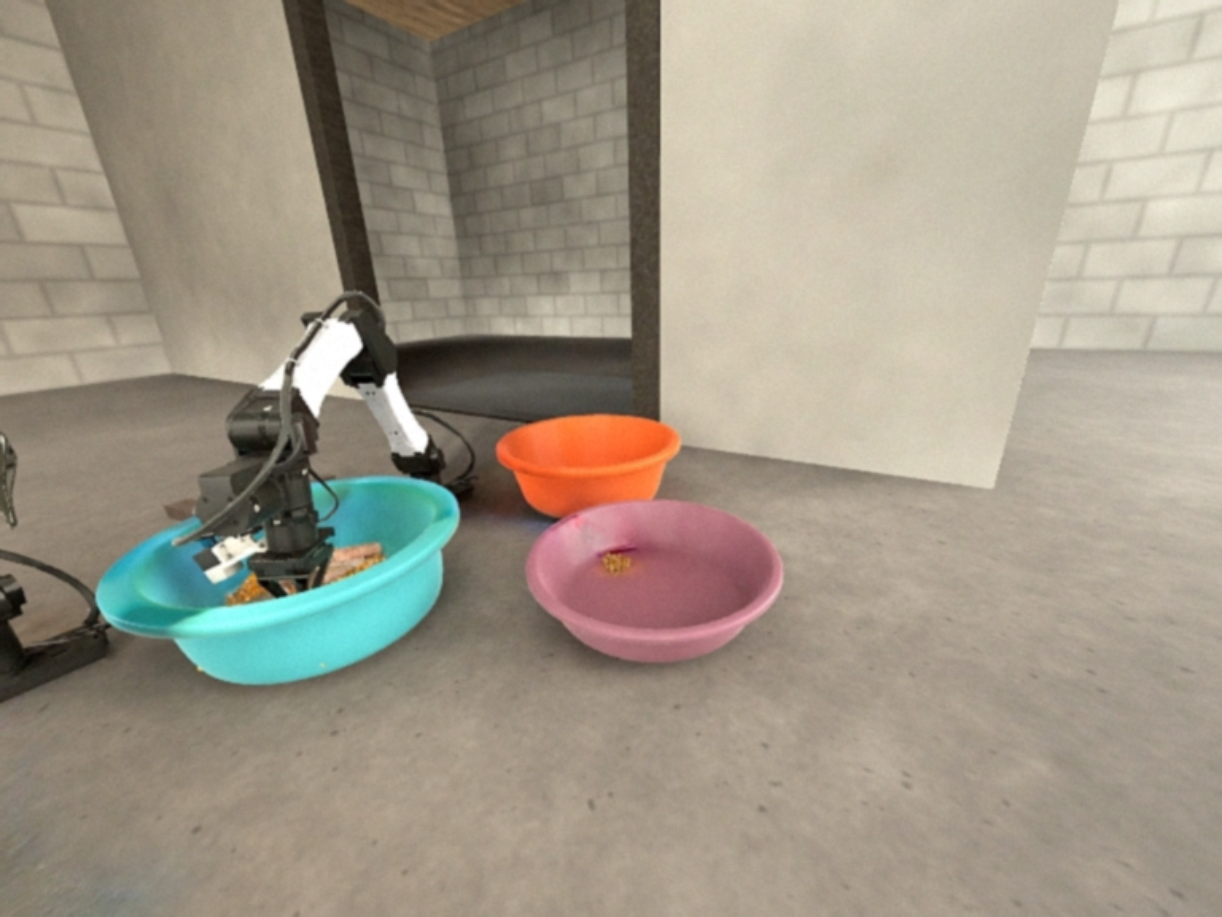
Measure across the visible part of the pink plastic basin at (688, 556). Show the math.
Actual size: about 34.2 cm
Opposite edges: (527, 581), (782, 581)
Size in the image = 782 - 527 = 255 px
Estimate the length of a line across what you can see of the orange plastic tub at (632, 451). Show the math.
Actual size: about 35.1 cm
Opposite edges: (517, 477), (681, 441)
Size in the image = sqrt((681 - 517)^2 + (477 - 441)^2) = 168 px
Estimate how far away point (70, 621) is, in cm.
72.8
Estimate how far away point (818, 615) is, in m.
0.683
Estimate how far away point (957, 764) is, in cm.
46.7
